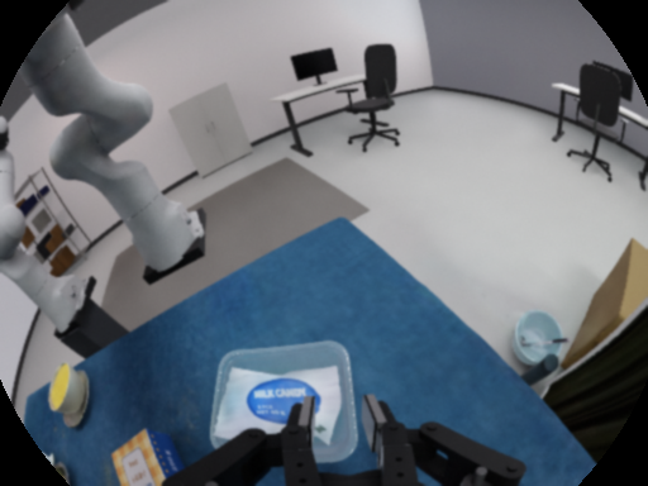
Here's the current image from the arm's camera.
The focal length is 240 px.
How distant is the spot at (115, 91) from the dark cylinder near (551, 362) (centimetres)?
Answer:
129.0
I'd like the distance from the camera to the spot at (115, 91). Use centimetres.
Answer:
24.9
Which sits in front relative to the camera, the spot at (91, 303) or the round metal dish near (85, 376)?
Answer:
round metal dish near (85, 376)
